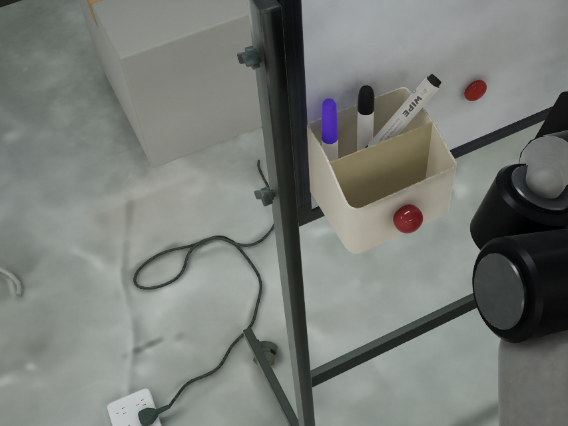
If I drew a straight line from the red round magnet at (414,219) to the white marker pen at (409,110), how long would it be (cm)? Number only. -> 11.0
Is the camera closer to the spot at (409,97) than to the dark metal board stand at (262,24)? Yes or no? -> no
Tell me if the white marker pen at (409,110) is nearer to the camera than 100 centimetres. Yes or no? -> yes
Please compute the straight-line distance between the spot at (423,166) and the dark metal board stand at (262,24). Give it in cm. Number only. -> 27.3
